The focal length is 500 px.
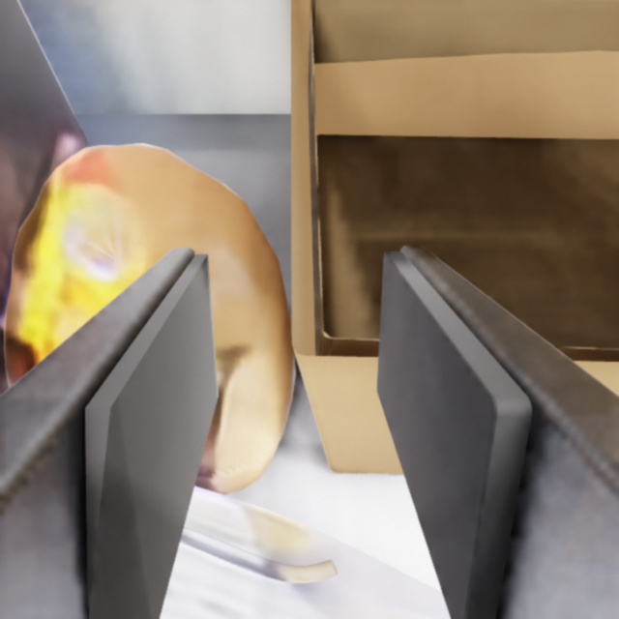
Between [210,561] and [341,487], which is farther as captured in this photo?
[341,487]

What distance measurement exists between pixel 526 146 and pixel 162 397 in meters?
0.267

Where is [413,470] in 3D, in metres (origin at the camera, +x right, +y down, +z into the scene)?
(0.014, 0.022, 0.068)

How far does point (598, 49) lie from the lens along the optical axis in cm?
23.8

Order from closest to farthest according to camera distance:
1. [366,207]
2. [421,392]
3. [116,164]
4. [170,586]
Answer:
1. [421,392]
2. [170,586]
3. [116,164]
4. [366,207]

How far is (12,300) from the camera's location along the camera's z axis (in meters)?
0.162

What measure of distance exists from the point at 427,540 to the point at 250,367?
10.5cm

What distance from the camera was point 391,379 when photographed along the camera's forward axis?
8.3 cm

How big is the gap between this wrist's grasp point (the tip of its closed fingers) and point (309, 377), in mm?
42

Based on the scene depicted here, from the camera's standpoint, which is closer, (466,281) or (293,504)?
(466,281)

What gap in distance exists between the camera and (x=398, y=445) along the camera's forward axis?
3.04 inches

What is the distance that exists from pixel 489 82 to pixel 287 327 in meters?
0.173

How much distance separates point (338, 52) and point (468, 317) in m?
0.218

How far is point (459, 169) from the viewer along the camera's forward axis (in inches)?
10.11

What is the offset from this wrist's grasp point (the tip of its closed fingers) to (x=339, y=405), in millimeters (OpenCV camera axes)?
(11, 25, 51)

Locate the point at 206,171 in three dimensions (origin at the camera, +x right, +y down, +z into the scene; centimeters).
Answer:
(-5.3, -7.1, 25.5)

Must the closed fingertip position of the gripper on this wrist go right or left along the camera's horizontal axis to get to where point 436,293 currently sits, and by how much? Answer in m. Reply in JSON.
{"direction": "right", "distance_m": 0.019}

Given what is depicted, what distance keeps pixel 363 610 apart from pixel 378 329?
105mm

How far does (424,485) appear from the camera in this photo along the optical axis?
0.063 metres

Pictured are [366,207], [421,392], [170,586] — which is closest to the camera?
[421,392]

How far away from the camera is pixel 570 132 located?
0.880 feet

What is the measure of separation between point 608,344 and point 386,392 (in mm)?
166

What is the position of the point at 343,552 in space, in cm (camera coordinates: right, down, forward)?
(1.0, 7.1, 14.6)

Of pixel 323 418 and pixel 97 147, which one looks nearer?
pixel 323 418

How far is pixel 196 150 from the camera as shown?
0.862ft

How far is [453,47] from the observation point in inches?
9.27

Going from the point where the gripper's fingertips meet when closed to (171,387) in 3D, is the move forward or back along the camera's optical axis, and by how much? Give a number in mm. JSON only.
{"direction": "back", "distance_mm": 33}
